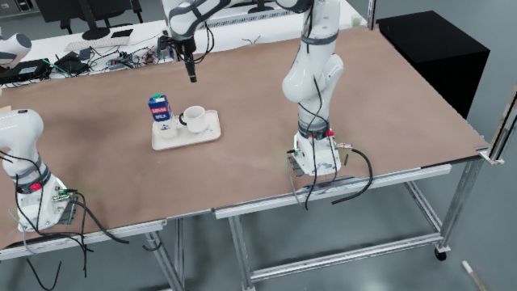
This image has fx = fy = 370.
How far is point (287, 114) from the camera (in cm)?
174.0
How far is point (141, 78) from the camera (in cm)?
212.0
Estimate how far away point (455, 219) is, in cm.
173.5
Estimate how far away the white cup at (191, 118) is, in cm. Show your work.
Physical span: about 12.0 cm
Edges: (190, 107), (194, 132)
Apparent span = sqrt((194 - 190)^2 + (132 - 107)^2) = 25 px
Depth = focal length * physical span / apparent span = 370 * 12.0 / 25 = 177.6 cm
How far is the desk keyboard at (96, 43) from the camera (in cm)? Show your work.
Physical span: about 42.3 cm
Edges: (66, 47), (128, 40)
Apparent span = sqrt((128 - 66)^2 + (47 - 40)^2) = 62 px
Depth = focal length * physical span / apparent span = 370 * 42.3 / 62 = 252.4 cm
